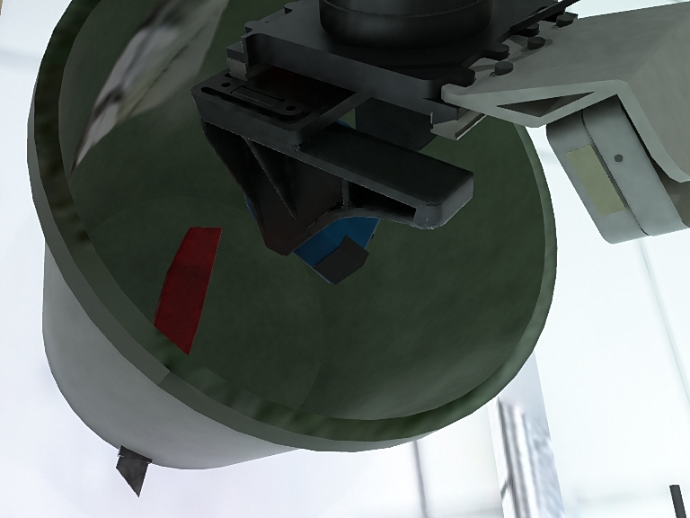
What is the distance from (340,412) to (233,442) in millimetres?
96

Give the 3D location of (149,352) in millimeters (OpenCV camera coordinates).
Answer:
(-65, 31, 218)

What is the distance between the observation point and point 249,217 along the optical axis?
451 millimetres

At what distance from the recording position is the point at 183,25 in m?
0.33

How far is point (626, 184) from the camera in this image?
167 mm

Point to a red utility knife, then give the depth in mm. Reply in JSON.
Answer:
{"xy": [181, 325], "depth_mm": 383}

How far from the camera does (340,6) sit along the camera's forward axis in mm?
199

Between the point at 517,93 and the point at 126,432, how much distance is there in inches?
9.99

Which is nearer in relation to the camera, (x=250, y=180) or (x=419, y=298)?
(x=250, y=180)

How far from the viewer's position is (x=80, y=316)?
0.26 meters

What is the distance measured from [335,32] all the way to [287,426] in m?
0.13

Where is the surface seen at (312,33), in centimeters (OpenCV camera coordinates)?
(-1.1, -7.3, 21.1)

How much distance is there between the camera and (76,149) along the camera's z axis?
12.50 inches

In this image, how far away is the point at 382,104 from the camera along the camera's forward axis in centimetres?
29.4

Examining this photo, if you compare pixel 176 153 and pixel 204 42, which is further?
pixel 176 153

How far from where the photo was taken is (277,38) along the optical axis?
0.21 meters

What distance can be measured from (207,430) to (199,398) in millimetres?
55

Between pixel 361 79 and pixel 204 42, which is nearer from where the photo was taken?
pixel 361 79
